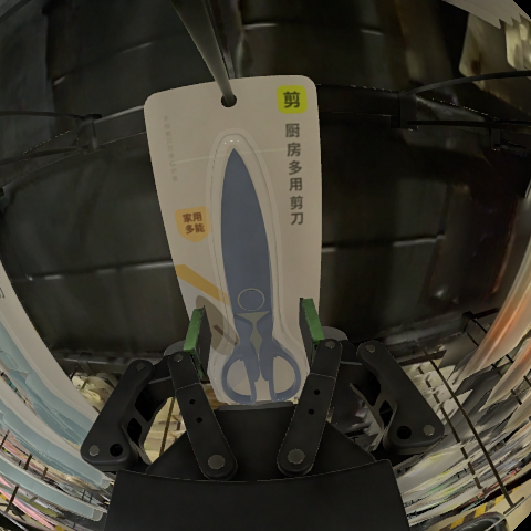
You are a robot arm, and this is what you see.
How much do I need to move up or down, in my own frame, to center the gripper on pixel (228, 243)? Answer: 1.7 inches up in the tool frame.
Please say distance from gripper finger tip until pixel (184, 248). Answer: The fingertips are 2.3 inches from pixel (184, 248).
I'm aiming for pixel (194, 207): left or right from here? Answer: Left!
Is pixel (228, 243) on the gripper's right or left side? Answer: Left!
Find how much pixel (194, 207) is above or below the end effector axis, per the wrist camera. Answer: Shift 2.6 inches up to line up.
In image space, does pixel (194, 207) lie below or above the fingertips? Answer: In the shot, pixel (194, 207) is above the fingertips.
